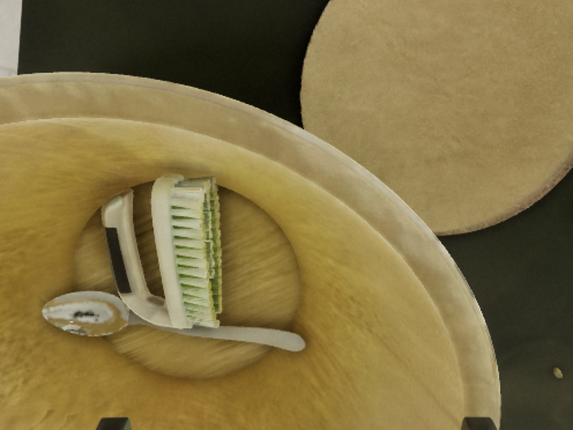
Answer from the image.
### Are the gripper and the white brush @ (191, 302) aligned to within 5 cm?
No.

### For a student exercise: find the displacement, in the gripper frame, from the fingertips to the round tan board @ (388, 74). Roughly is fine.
Right 6 cm, up 7 cm, forward 19 cm.

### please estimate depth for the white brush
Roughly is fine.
About 30 cm.

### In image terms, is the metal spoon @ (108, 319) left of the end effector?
Yes.

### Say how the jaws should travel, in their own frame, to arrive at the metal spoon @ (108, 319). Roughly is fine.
Left 12 cm, down 9 cm, forward 17 cm.

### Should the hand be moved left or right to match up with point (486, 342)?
Right.

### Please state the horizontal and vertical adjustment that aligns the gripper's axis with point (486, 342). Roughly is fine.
Right 7 cm, down 1 cm.

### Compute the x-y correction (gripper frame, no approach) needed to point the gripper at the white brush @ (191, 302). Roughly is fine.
Left 6 cm, down 6 cm.

